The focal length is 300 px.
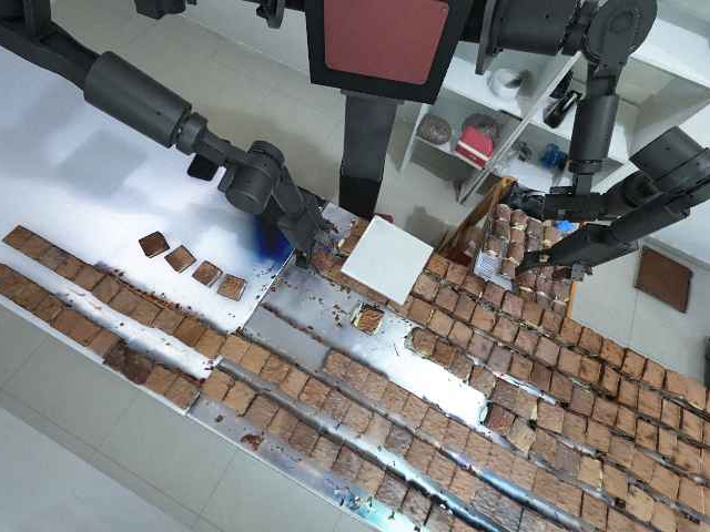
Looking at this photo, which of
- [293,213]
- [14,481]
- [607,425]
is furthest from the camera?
[14,481]

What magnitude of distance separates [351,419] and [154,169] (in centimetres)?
91.7

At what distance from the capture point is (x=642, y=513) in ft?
2.197

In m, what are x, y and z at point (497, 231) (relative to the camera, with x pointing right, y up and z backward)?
(0.496, 0.121, -1.024)

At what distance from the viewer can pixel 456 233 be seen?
1552mm

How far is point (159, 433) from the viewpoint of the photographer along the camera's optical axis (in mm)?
1413

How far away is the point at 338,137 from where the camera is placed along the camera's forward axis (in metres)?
2.088

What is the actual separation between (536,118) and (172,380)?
1.672 metres

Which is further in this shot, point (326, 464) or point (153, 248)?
point (153, 248)

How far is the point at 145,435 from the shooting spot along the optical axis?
55.44 inches

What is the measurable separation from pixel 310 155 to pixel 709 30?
6.125 feet

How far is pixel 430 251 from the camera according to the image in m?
0.847

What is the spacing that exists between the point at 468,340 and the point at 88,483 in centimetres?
164.3

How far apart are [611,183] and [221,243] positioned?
220.6 centimetres

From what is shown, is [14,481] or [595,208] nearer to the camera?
[595,208]

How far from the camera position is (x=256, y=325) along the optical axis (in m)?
0.782

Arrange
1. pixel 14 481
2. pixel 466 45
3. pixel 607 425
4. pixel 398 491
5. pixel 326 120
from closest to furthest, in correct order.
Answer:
pixel 398 491
pixel 607 425
pixel 14 481
pixel 466 45
pixel 326 120

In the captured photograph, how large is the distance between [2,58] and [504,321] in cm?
181.2

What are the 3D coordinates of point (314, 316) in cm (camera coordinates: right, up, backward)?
(-10.9, -13.7, -80.1)

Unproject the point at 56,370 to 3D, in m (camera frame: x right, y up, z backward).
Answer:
(-1.464, -0.514, -1.473)

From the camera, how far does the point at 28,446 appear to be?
4.164ft

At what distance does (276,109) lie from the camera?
213.4 cm

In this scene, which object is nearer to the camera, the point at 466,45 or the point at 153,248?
the point at 153,248
